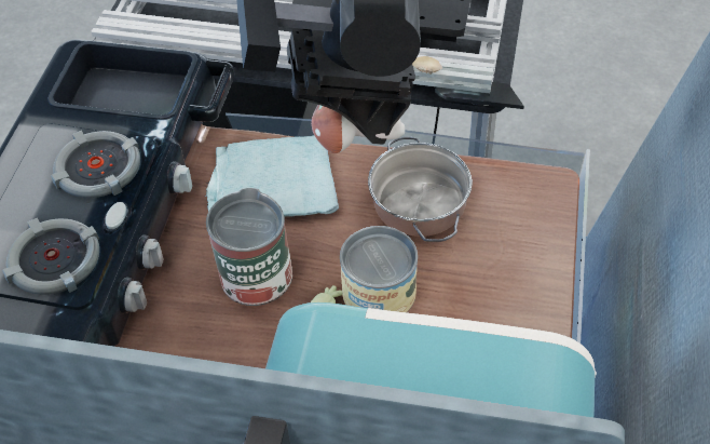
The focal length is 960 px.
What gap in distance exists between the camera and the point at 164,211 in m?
0.913

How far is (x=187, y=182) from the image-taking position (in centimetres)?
92.3

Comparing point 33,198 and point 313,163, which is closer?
point 33,198

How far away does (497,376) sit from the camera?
0.630 m

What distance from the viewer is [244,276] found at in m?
0.826

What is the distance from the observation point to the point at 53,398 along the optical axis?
0.594 metres

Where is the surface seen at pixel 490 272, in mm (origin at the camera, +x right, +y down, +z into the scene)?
(124, 46, 876)

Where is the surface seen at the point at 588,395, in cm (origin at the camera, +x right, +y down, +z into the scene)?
(15.6, 11.6, 64.0)

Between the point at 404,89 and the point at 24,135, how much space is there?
397 mm

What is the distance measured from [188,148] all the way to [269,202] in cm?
17.9

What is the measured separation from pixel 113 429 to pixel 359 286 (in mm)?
263

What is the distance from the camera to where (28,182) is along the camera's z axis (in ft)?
2.953

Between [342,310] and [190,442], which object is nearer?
[190,442]

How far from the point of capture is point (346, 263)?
82.6cm

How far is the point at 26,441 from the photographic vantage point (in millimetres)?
656

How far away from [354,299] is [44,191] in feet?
1.011
